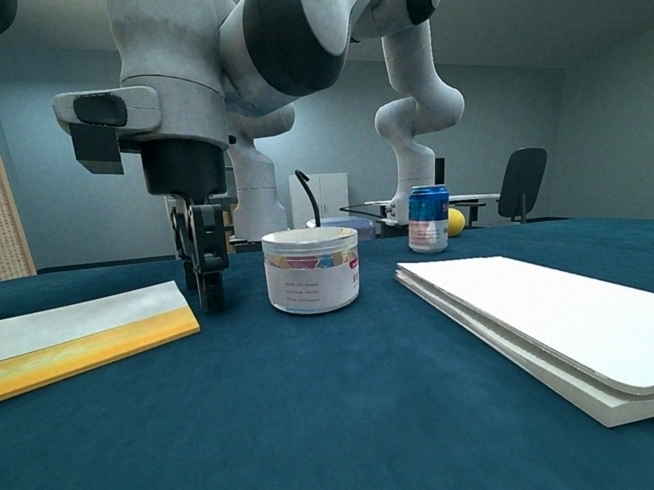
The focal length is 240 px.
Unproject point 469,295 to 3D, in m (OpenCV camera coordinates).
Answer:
(0.118, 0.042, 0.202)

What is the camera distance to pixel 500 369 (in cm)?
14.5

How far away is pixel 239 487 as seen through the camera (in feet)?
0.309

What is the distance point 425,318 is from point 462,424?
0.100m

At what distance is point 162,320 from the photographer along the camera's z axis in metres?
0.222

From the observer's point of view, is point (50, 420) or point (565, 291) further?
point (565, 291)

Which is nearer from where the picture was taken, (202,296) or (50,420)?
(50,420)

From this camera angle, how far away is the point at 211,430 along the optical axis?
0.119 meters

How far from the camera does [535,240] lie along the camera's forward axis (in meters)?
0.466

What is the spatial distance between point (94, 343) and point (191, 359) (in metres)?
0.089

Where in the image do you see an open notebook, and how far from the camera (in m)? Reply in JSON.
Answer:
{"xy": [551, 318], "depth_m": 0.160}

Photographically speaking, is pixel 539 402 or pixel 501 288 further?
pixel 501 288

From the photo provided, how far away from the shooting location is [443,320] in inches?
8.00

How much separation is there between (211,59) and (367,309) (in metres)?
0.282

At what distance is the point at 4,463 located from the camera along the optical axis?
109 millimetres

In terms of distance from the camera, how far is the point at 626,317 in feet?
0.517

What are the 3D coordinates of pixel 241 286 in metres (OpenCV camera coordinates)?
(-0.112, 0.054, 0.321)

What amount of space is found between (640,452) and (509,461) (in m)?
0.052
